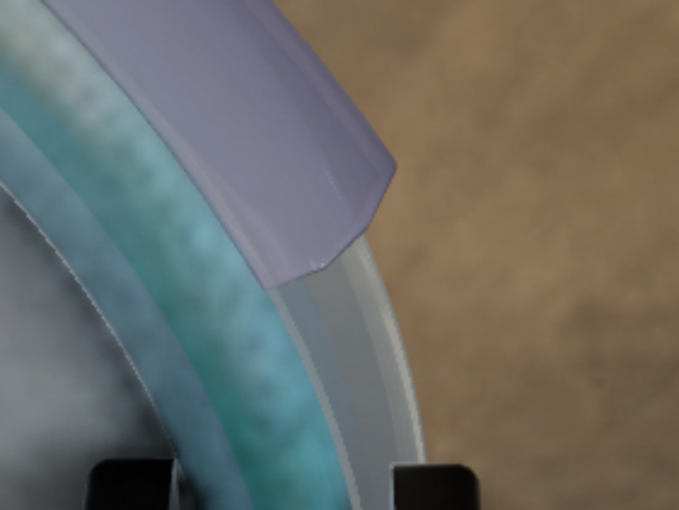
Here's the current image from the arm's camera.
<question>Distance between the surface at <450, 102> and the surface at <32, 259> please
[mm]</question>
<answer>135 millimetres</answer>
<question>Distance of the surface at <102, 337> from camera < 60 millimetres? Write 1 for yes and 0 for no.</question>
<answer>0</answer>
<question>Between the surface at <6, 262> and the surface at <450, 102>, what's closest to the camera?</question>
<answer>the surface at <6, 262></answer>
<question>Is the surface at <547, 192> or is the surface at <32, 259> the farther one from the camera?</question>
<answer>the surface at <547, 192></answer>
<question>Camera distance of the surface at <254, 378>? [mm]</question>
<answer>128 millimetres</answer>
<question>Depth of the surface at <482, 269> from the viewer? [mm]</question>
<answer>275 millimetres</answer>
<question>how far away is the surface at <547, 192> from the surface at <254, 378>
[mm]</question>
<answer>143 millimetres</answer>
